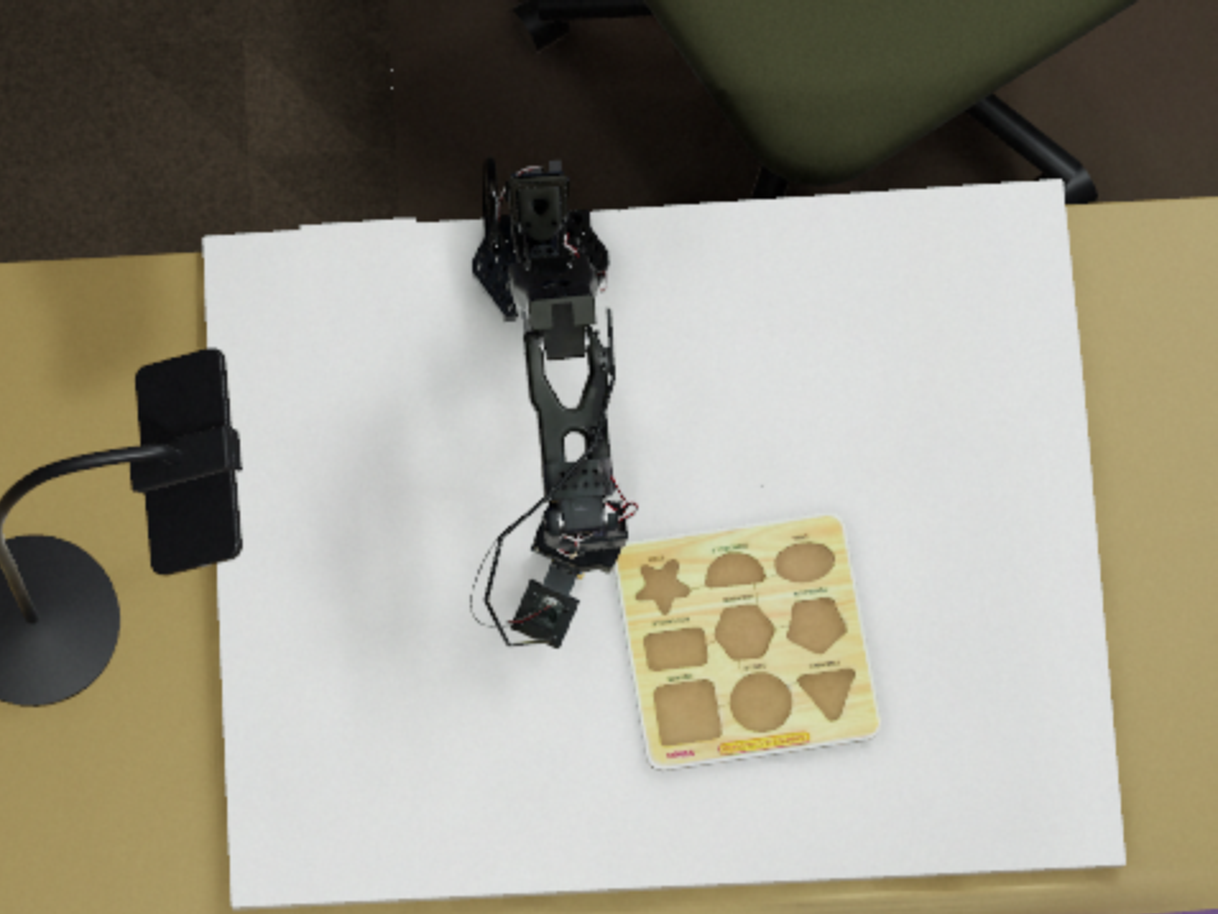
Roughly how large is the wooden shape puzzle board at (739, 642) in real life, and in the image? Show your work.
Real size ≈ 18.8 cm
Endpoints: (628, 661), (862, 622)
Size in pixels = √((862 − 628)² + (661 − 622)²) = 237 px
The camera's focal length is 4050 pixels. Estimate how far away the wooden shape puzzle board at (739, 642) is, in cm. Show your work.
Distance from the camera = focal length × real size / size in pixels = 4050 × 18.8 / 237 = 321.3 cm
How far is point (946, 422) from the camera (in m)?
3.244
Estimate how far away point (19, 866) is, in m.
3.222
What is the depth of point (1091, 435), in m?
3.256
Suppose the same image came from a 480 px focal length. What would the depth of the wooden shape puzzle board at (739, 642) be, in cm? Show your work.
Distance from the camera = focal length × real size / size in pixels = 480 × 18.8 / 237 = 38.1 cm
